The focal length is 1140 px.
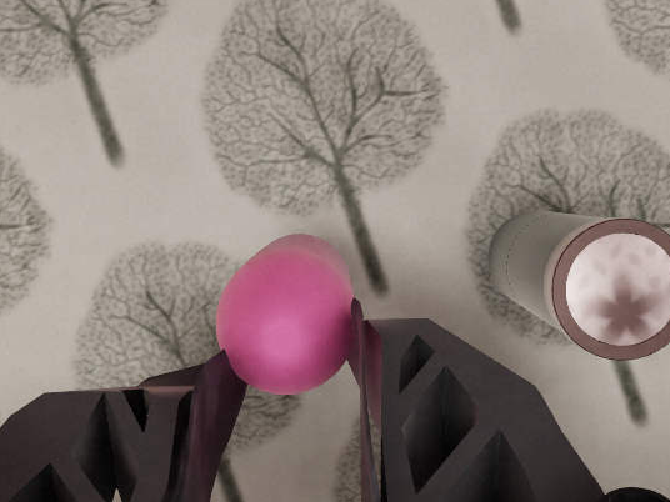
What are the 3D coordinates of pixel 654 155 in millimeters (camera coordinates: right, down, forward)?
(68, -20, 242)

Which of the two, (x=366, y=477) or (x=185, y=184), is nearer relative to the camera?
(x=366, y=477)

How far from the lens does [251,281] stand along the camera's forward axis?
14.1 cm

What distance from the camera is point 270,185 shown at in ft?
0.794

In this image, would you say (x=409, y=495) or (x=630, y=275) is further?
(x=630, y=275)

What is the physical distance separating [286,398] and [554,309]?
90mm

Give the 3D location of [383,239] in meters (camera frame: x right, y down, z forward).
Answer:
(0.010, -0.003, 0.243)

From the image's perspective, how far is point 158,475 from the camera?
0.400ft

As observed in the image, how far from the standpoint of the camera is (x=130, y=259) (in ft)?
0.797

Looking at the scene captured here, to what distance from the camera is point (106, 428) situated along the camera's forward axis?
140 millimetres

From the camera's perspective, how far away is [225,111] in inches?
9.48

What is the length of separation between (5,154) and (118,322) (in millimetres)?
43

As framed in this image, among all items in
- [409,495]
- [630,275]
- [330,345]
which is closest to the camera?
[409,495]

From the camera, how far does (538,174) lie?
0.242 metres

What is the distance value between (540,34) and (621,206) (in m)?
0.040

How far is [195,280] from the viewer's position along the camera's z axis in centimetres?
24.3

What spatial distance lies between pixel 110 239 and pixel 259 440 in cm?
5.4

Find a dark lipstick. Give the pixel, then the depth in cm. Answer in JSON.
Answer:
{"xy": [501, 240], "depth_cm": 22.7}
